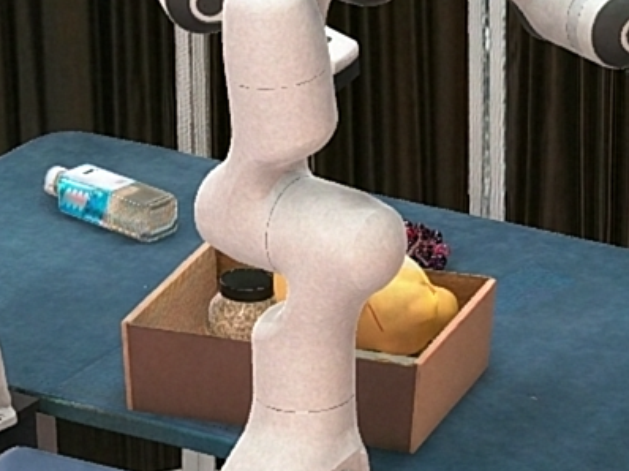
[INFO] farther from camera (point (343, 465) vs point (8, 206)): point (8, 206)
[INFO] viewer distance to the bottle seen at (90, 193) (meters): 5.1
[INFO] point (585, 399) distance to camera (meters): 4.6
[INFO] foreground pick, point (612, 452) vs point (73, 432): point (612, 452)
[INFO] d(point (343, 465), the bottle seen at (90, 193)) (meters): 0.9
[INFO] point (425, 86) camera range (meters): 5.5
